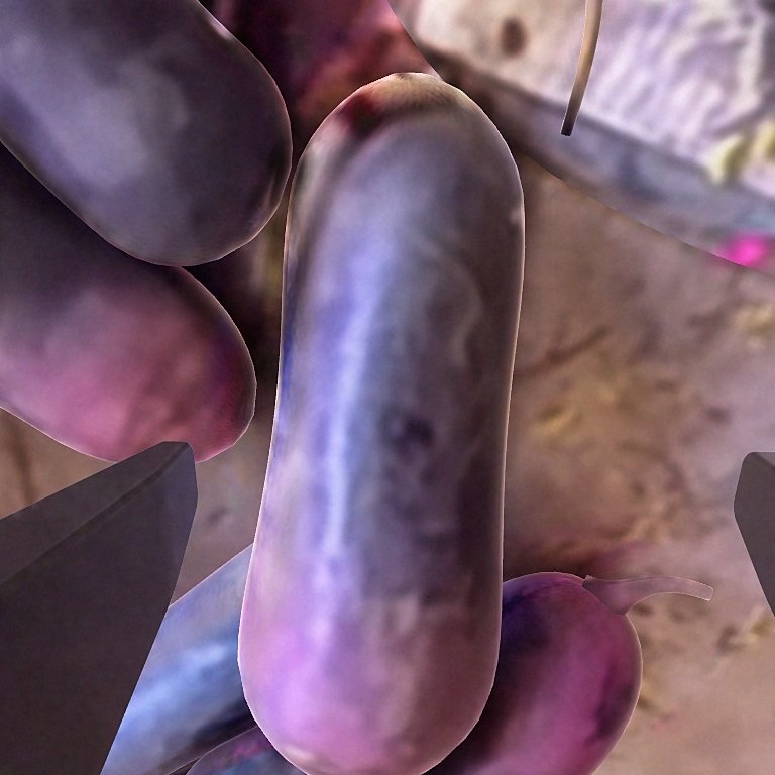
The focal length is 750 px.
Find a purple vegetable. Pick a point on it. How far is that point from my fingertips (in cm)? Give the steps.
Where the fingertips would meet: pixel (464, 480), depth: about 11.0 cm
Purple vegetable: pixel (380, 606), depth: about 17.4 cm
Ahead = object depth - fingertip depth = 17.4 - 11.0 = 6.4 cm
Right of the fingertips: about -1.3 cm
Down from the fingertips: about 3.7 cm
Distance = sqrt(ahead^2 + right^2 + down^2) = sqrt(6.4^2 + (-1.3)^2 + 3.7^2) = 7.5 cm
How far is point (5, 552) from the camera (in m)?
0.071
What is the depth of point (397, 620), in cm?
17.5
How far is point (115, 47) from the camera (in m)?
0.162
